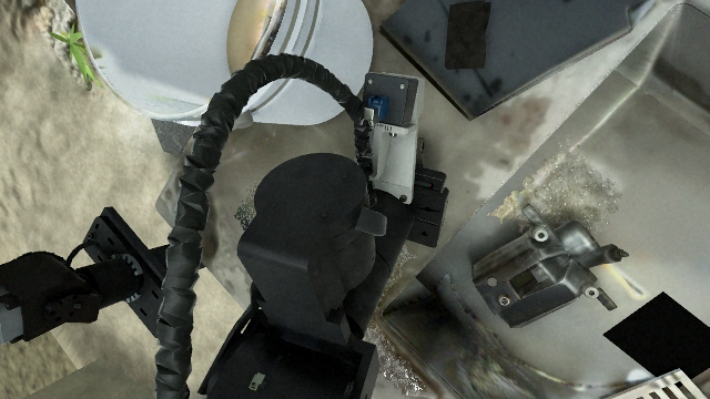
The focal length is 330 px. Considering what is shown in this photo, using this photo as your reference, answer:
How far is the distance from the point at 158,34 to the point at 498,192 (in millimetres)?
441

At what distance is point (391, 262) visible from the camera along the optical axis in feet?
0.777

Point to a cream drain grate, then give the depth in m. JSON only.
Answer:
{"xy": [648, 385], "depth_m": 0.427}

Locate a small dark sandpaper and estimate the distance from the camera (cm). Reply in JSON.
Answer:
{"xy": [463, 28], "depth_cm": 31.1}

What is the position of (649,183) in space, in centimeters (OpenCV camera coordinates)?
(36.4, -2.0, 41.2)

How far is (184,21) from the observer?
324 mm

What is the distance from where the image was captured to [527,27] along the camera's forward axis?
0.301 metres

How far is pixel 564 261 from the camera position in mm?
401

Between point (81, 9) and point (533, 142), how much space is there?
0.387 meters

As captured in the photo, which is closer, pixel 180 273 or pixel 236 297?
pixel 180 273

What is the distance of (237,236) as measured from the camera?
1.445ft

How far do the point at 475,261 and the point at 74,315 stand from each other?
523mm

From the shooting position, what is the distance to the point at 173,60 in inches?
12.29

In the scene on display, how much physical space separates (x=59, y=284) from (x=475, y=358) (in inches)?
20.31

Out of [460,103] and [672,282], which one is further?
[672,282]

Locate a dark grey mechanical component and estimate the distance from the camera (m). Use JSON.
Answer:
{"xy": [533, 258], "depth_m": 0.403}

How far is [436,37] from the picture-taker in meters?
0.325

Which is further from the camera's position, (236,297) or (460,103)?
(236,297)

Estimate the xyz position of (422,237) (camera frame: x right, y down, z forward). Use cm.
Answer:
(5.8, 3.3, 28.7)

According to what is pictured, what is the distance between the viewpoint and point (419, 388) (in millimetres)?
375
